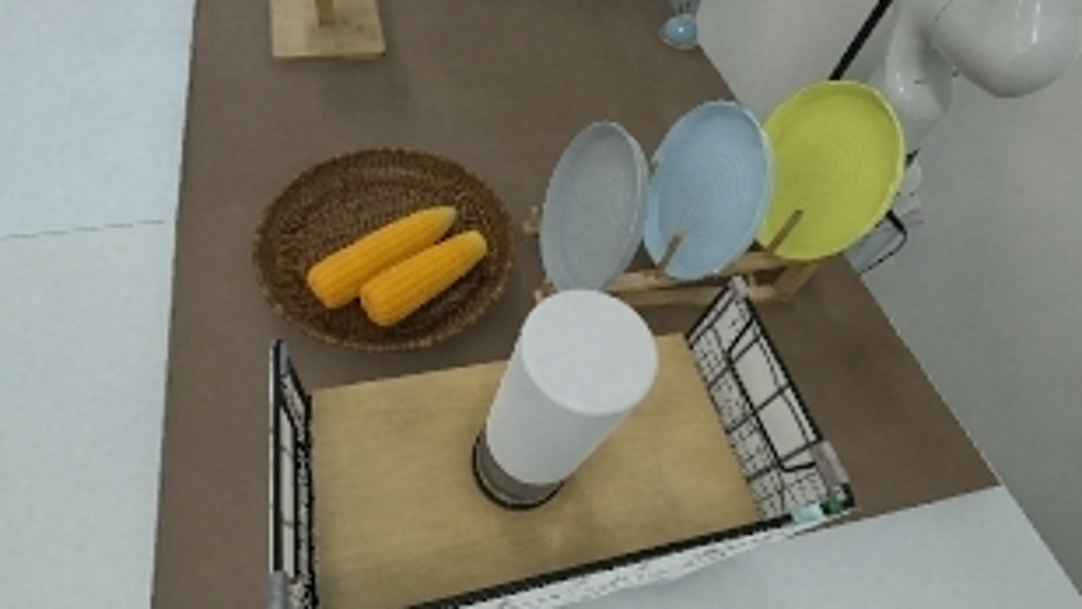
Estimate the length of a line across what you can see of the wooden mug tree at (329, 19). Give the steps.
True size ≈ 15.5 cm
Edges: (273, 24), (377, 15)
Size in the image = √((377 - 273)² + (24 - 15)²) = 104 px
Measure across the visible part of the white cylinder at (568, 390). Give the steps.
True size ≈ 5.7 cm
Edges: (517, 343), (613, 430)
Size in the image = √((613 - 517)² + (430 - 343)²) = 130 px
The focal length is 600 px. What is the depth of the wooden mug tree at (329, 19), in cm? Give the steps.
Distance from the camera = focal length · true size / size in the image = 600 · 15.5 / 104 = 89.4 cm
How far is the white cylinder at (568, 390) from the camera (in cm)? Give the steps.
Distance from the camera = focal length · true size / size in the image = 600 · 5.7 / 130 = 26.3 cm
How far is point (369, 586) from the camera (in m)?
0.357
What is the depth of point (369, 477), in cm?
39.4
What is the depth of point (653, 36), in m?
1.023
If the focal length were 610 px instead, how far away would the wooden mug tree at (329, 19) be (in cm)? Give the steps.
Distance from the camera = focal length · true size / size in the image = 610 · 15.5 / 104 = 90.9 cm
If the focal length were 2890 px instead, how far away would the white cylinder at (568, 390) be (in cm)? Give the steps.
Distance from the camera = focal length · true size / size in the image = 2890 · 5.7 / 130 = 126.7 cm
